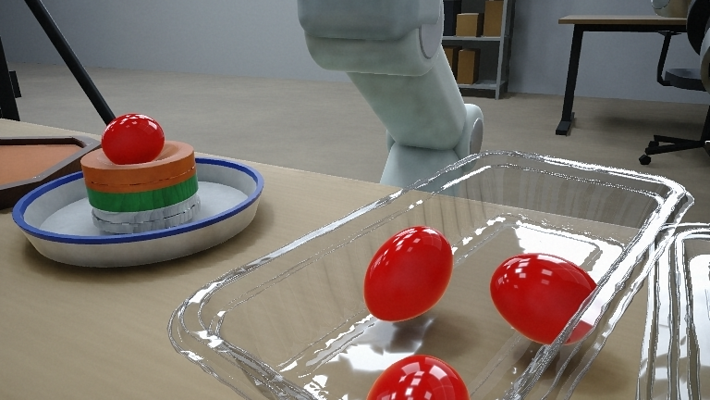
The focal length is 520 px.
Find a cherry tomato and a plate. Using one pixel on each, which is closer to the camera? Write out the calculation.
Cherry tomato: at (395, 291), depth ≈ 17.6 cm
Plate: at (50, 218), depth ≈ 28.3 cm
Comparison: 17.6 < 28.3
Closer to the camera: cherry tomato
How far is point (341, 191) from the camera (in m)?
0.329
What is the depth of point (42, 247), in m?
0.240
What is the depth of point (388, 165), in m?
1.178
